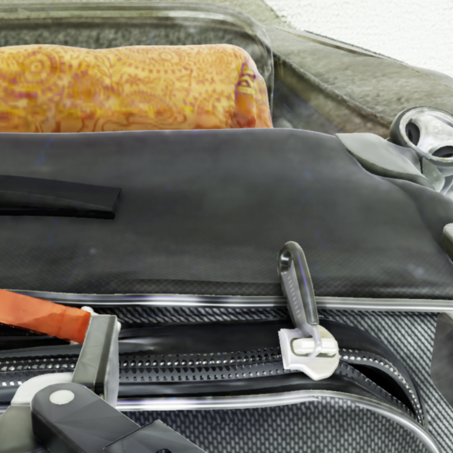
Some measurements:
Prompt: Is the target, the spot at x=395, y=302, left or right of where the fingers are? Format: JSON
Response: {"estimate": "right"}

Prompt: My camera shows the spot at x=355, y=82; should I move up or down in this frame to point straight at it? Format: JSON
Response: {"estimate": "up"}

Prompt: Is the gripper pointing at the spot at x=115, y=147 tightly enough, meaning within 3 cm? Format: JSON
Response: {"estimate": false}

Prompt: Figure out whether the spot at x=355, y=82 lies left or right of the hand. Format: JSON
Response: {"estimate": "right"}

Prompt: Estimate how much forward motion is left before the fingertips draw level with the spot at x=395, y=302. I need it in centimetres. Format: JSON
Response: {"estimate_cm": 3.2}

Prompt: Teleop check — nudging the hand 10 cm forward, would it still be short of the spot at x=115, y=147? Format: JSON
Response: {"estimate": true}

